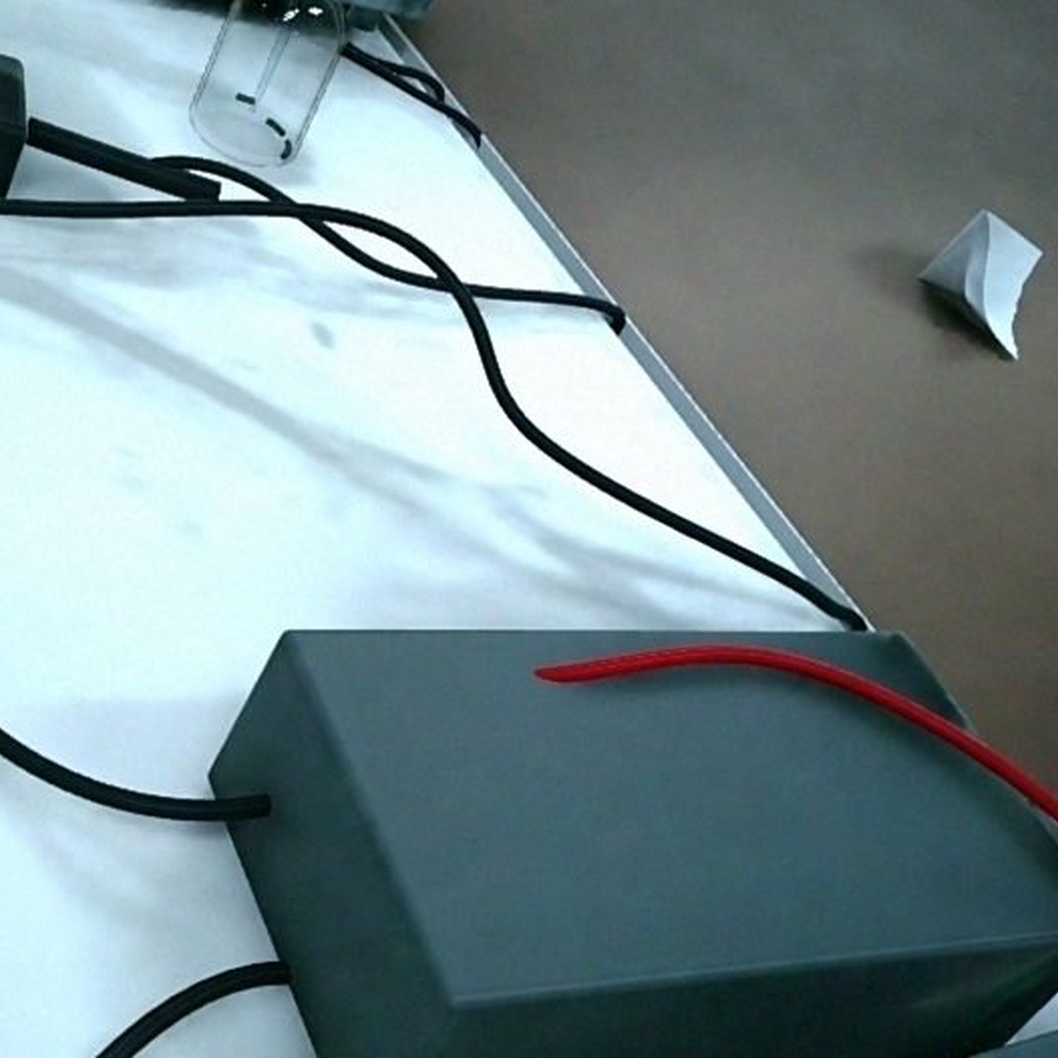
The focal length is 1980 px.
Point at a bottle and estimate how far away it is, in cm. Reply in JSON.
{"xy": [302, 47], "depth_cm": 68.9}
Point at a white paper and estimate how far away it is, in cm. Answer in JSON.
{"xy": [962, 270], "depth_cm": 82.8}
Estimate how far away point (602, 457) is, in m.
0.664
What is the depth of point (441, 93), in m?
0.830
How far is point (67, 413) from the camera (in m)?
0.571
